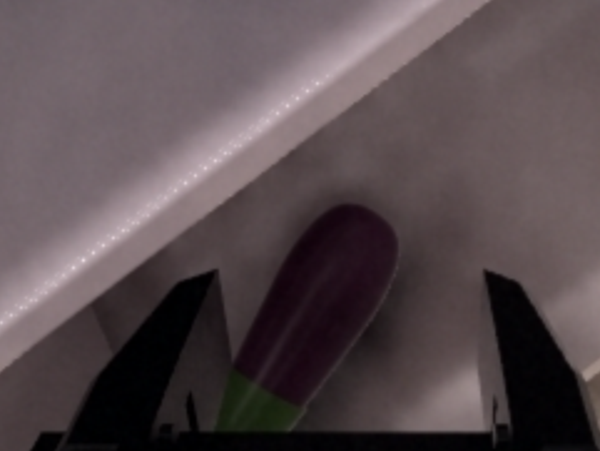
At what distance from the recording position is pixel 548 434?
0.110m

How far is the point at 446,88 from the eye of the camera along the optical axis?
246 millimetres

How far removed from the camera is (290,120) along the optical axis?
77mm

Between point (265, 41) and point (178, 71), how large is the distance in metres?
0.010

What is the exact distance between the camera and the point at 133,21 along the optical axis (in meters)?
0.091

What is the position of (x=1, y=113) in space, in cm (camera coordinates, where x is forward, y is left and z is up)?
(9.3, 3.3, 1.3)

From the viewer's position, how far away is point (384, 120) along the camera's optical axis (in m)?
0.250

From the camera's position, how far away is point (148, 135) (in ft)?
0.270

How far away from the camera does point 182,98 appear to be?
82 millimetres

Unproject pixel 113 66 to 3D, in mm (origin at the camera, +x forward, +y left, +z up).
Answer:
(89, 20, 17)

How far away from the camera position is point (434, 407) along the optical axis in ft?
0.670

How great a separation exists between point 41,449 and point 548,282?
0.442 ft
